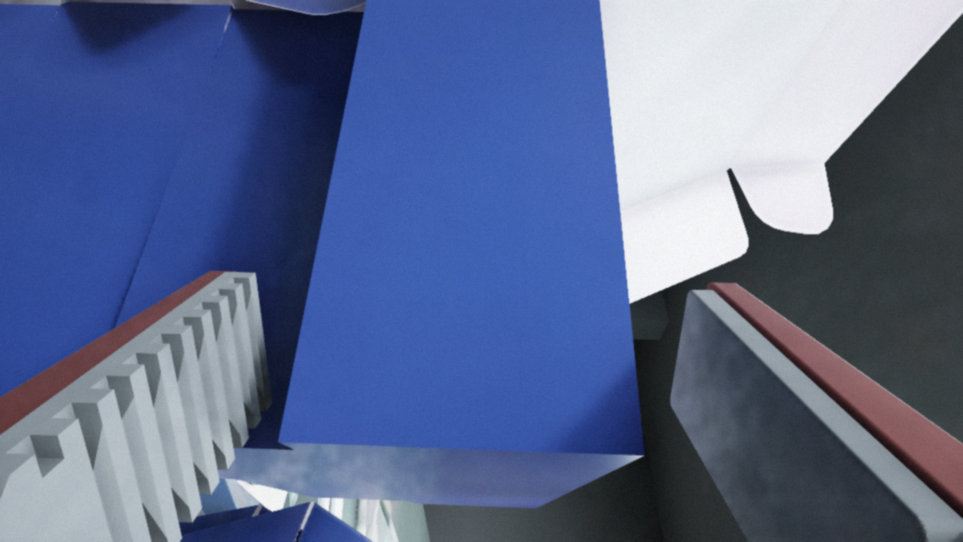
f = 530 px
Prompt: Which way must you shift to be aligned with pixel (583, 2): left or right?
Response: Right.

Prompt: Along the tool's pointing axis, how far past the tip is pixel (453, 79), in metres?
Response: Around 0.025 metres.

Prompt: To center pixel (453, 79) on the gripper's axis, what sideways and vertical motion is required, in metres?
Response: 0.003 metres to the left / 0.035 metres up.

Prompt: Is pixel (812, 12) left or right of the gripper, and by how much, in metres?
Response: 0.104 metres to the right.

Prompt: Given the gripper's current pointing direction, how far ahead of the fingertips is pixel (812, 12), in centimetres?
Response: Around 11.8 centimetres.

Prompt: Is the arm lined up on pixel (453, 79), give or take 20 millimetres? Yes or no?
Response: No.

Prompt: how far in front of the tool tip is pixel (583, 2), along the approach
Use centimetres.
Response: Around 3.9 centimetres.

